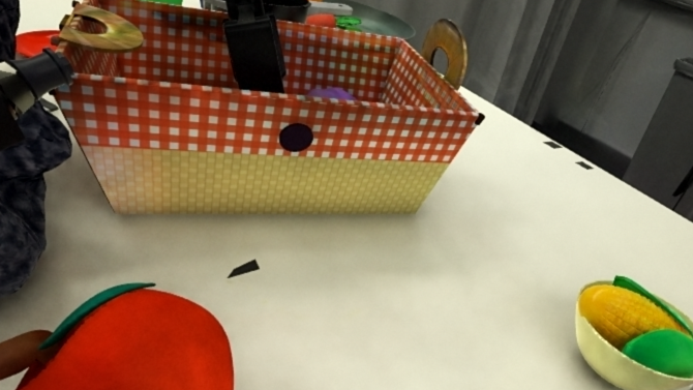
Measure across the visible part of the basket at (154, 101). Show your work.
Actual span ≈ 25.5 cm
Opposite edges: (53, 96), (471, 132)
Span in pixels = sqrt((471 - 53)^2 + (132 - 96)^2) = 420 px
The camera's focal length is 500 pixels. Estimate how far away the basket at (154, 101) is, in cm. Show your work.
Distance = focal length * actual span / span in pixels = 500 * 25.5 / 420 = 30.4 cm
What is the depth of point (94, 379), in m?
0.155
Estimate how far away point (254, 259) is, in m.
0.325
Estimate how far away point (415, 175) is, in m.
0.382
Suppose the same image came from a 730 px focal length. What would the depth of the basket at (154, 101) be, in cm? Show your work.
Distance = focal length * actual span / span in pixels = 730 * 25.5 / 420 = 44.3 cm
